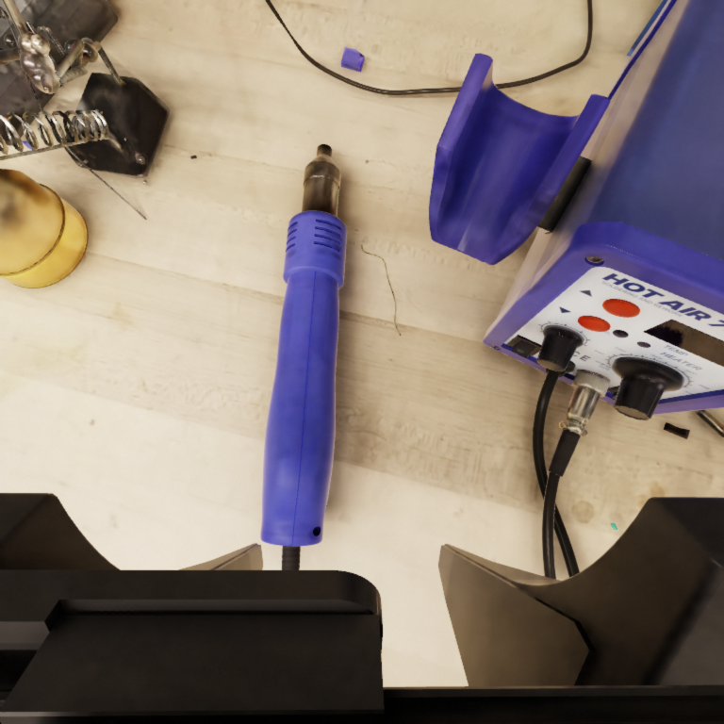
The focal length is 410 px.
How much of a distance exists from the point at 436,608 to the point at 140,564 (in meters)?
0.176

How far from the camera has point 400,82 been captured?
0.974 feet

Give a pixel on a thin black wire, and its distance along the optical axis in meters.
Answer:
(269, 2), 0.314 meters

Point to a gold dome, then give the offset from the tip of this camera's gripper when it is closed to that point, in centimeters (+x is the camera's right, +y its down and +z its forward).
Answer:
[73, 224], offset (-18.8, -16.3, 12.0)

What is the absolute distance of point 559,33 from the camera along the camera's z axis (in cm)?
29.7

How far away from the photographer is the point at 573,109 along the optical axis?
0.936ft

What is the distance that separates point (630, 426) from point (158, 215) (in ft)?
1.102

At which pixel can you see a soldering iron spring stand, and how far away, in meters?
(94,139), 0.251 meters

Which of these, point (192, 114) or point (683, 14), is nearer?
point (683, 14)

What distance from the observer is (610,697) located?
0.123ft

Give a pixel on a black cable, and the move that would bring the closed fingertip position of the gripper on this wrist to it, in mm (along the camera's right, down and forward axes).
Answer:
(542,411), offset (102, -44, 71)

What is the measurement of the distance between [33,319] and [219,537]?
19.4cm

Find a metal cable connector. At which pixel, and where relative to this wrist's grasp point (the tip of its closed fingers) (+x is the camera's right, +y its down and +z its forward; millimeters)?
(584, 387), offset (121, -58, 63)

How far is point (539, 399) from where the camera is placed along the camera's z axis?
224 mm

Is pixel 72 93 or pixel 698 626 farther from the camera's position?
pixel 72 93

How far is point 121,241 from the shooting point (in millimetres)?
285

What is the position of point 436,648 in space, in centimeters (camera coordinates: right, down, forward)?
(4.1, 15.9, 22.8)

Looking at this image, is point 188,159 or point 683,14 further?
point 188,159

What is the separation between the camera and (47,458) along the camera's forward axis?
0.260m

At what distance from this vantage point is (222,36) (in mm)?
313

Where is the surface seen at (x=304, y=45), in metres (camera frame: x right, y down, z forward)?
(-0.043, -0.237, 0.307)

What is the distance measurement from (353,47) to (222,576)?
1.205 feet
